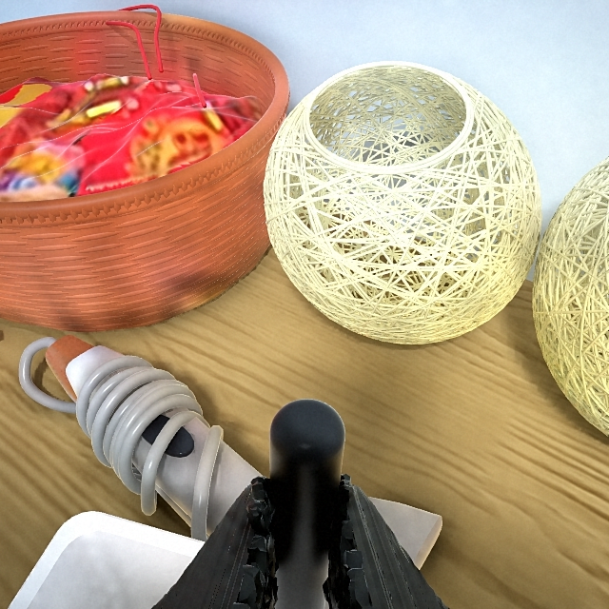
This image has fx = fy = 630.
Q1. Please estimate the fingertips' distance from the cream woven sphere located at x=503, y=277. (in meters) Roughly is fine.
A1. Roughly 0.20 meters.

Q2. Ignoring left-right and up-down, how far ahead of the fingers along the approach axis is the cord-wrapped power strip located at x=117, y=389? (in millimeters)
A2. Roughly 135 millimeters.

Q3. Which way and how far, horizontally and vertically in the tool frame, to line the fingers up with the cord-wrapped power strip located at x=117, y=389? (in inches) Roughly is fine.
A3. Left: 3 inches and down: 3 inches.

